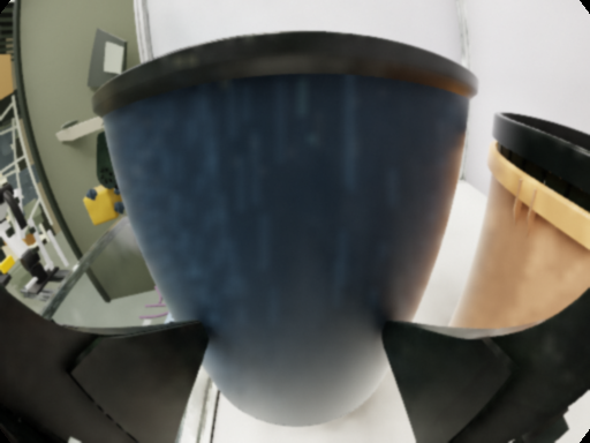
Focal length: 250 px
1. So which is further, pixel x=221, y=224 or pixel x=454, y=217?
pixel x=454, y=217
2. How far are pixel x=146, y=195 and the blue bin located at x=297, y=286 from each other (cm)?
6.2
3. depth from camera for the blue bin located at x=297, y=286
[cm]
8.3
